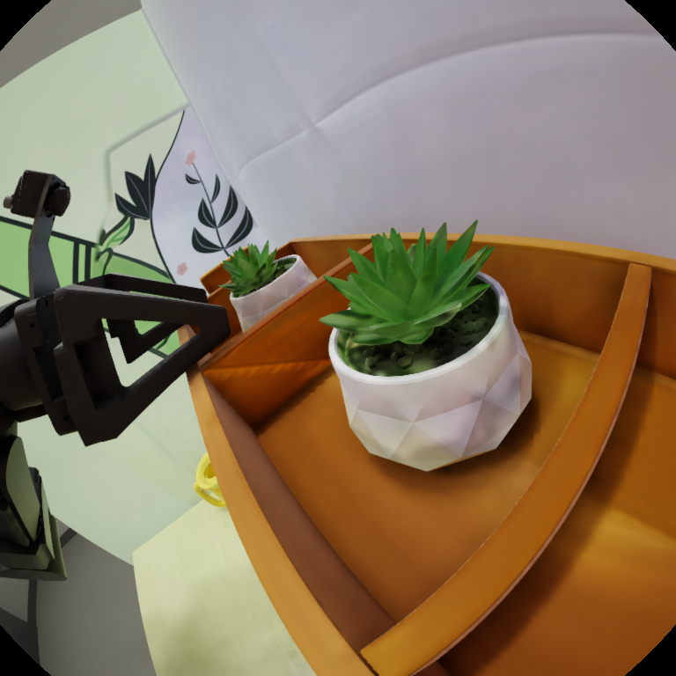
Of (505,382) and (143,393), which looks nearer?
(505,382)

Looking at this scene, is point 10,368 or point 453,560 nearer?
point 453,560

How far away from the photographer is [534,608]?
0.137 feet

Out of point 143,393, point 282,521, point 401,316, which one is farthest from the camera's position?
point 143,393

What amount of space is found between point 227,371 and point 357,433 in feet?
0.227

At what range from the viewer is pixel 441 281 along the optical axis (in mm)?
82

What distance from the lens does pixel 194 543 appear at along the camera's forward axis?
47.5 centimetres

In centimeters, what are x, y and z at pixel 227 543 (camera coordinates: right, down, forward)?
(-20.7, 38.6, 45.7)

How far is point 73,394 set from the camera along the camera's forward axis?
0.291 feet

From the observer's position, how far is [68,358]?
85 millimetres

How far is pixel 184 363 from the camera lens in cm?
12.7

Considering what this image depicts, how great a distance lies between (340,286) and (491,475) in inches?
2.87

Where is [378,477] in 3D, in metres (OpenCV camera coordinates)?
(0.014, 0.048, 0.096)

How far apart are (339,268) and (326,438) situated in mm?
83

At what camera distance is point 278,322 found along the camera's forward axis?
14.0 centimetres

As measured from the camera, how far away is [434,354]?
0.074 meters

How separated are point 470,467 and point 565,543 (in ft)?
0.130

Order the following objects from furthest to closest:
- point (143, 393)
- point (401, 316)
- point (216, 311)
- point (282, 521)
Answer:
point (216, 311) → point (143, 393) → point (401, 316) → point (282, 521)

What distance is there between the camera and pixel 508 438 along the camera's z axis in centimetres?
8.5

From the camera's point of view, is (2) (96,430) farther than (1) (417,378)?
Yes

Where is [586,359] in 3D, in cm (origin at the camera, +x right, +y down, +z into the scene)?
(9.5, 0.8, 9.0)

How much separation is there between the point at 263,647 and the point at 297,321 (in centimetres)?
48.6

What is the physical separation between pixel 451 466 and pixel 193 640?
585mm
